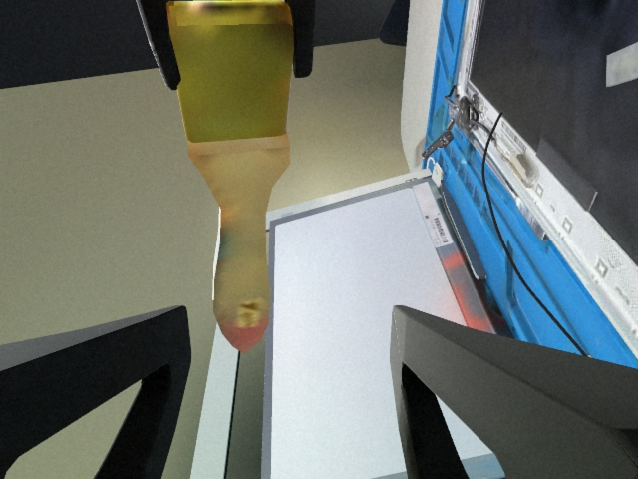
What's the distance to point column 605, row 309 from the camera position? Answer in meters. Leave out the unit.
0.191
Now determine: the paint brush at column 238, row 41 or the laptop bezel at column 206, row 452, which is farther from the camera?
laptop bezel
Say whether the long thin strip at column 448, row 204 is located less than 0.3 metres from the camera that shot this.
no
Give me the range from the camera to point column 515, row 316. Answer in meters. Leave out the unit.
0.279
